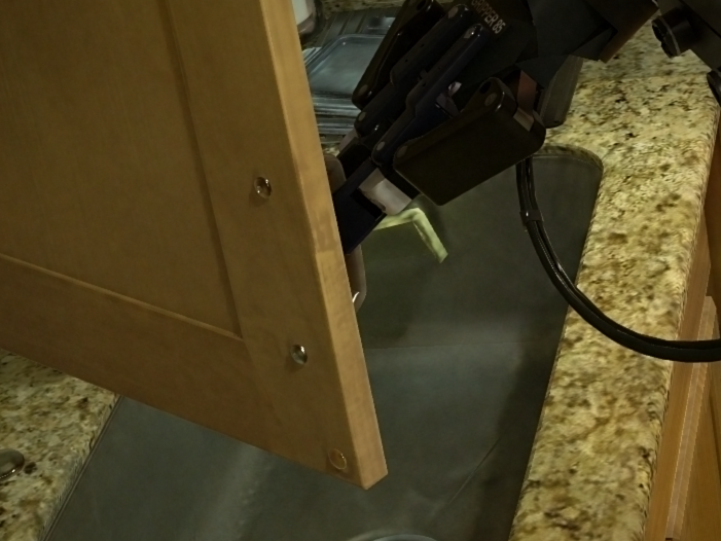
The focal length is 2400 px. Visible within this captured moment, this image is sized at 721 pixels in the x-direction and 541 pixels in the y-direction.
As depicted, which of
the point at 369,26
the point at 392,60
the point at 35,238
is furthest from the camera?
the point at 369,26

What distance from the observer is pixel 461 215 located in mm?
2440

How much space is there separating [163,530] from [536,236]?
1.15m

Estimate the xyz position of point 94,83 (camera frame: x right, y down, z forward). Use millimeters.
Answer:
(-111, -78, 1002)

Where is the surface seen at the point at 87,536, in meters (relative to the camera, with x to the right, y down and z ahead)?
(-0.231, 0.225, 2.029)

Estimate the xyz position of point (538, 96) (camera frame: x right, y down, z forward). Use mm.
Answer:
(83, -81, 1118)

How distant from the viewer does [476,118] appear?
3.005ft

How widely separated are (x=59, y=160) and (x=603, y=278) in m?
1.13

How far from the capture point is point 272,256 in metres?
0.97

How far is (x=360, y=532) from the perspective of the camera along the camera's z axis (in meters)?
2.28

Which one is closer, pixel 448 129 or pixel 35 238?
pixel 448 129

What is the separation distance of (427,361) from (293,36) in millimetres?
1603

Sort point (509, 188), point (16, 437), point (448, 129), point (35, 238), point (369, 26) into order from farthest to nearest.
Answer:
point (369, 26) > point (509, 188) > point (16, 437) > point (35, 238) > point (448, 129)

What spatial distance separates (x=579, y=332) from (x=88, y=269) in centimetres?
102.2

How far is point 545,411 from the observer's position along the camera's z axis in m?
1.95

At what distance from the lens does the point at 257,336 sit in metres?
1.00

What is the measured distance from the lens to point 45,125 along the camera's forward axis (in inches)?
41.05

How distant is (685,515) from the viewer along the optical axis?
7.238 ft

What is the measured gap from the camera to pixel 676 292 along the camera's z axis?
207.8 cm

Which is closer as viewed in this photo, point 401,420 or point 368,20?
point 401,420

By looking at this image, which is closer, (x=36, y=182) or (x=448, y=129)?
(x=448, y=129)

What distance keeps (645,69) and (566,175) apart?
0.17 metres

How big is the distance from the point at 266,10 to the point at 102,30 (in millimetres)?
108
